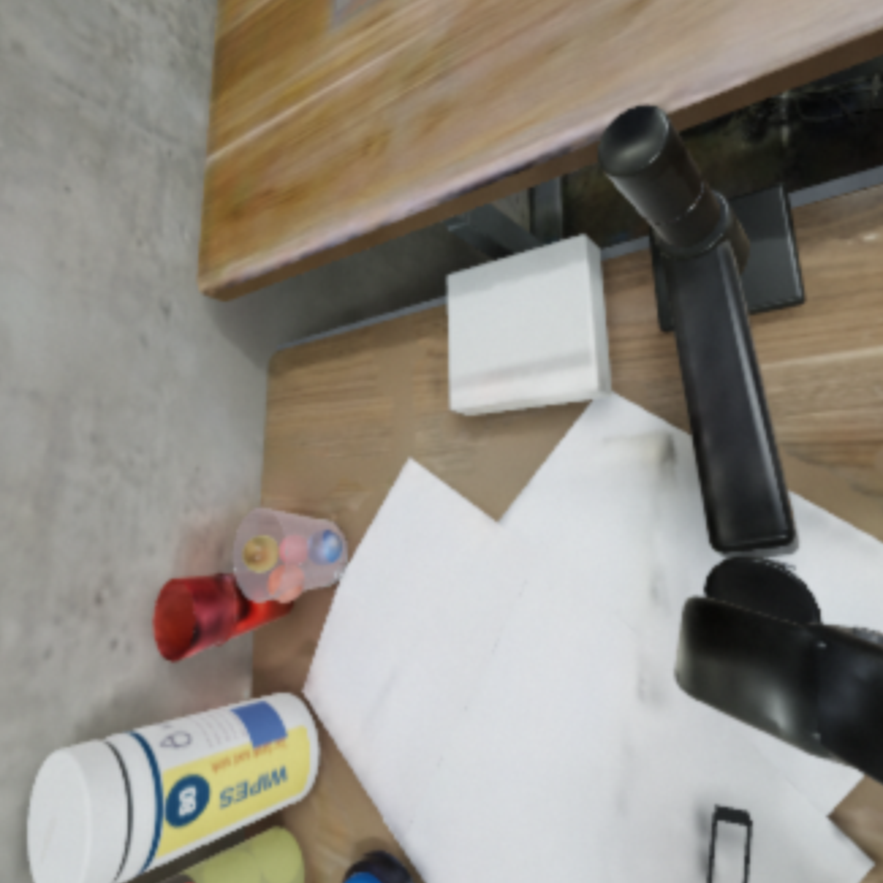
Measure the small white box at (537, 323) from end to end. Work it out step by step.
Real span ≈ 14.4 cm
Endpoints: (448, 332), (605, 317)
Span in the image = √((605 − 448)² + (332 − 317)²) = 158 px
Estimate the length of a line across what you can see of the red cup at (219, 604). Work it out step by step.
Real span ≈ 6.6 cm
Endpoints: (208, 576), (232, 638)
Span in the image = √((232 − 208)² + (638 − 576)²) = 66 px
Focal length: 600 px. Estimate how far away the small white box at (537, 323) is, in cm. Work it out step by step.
Distance from the camera = focal length × real span / span in the image = 600 × 14.4 / 158 = 54.7 cm
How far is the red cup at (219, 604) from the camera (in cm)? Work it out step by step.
Distance from the camera = focal length × real span / span in the image = 600 × 6.6 / 66 = 60.0 cm
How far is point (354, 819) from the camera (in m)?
0.578
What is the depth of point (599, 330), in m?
0.489
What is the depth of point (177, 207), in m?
0.698
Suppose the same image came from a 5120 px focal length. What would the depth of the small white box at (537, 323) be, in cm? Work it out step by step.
Distance from the camera = focal length × real span / span in the image = 5120 × 14.4 / 158 = 466.6 cm
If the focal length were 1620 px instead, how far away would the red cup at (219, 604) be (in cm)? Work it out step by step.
Distance from the camera = focal length × real span / span in the image = 1620 × 6.6 / 66 = 162.0 cm
